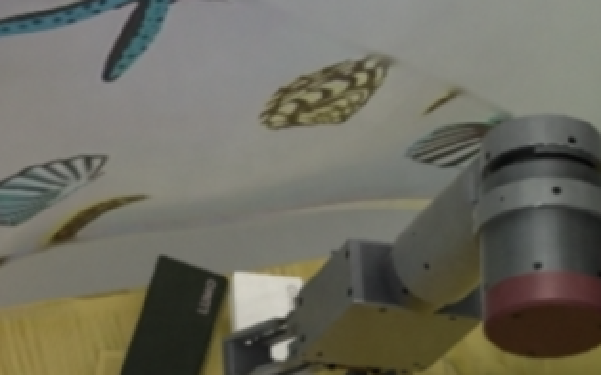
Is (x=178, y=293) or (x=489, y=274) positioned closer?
(x=489, y=274)

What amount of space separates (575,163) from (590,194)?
19mm

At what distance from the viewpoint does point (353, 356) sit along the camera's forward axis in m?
1.373

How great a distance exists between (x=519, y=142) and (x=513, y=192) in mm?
31

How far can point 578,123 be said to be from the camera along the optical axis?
3.900ft

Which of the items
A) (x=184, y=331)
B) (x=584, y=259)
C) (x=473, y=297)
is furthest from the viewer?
(x=184, y=331)

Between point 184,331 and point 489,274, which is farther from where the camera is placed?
point 184,331

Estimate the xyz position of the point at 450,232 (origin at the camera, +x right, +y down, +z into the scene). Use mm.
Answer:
(79, 24, 1249)

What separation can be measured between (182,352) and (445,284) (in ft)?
1.194

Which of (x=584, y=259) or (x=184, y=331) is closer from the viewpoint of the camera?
(x=584, y=259)

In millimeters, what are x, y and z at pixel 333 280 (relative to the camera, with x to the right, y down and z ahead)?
(19, 52, 1336)

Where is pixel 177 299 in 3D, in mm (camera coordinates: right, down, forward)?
(-83, 76, 1620)

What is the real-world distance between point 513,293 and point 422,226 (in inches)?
5.46

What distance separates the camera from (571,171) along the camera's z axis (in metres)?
1.171

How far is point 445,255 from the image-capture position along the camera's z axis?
1262 millimetres

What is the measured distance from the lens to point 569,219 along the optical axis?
1.157 metres

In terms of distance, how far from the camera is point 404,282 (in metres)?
1.297

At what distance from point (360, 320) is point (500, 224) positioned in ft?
0.595

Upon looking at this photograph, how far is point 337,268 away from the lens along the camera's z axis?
4.374 ft

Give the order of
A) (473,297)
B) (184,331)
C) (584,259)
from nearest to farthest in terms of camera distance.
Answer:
(584,259), (473,297), (184,331)

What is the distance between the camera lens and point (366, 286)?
1314 millimetres

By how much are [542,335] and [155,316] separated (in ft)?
1.620

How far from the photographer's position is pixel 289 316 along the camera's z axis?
139.6 centimetres
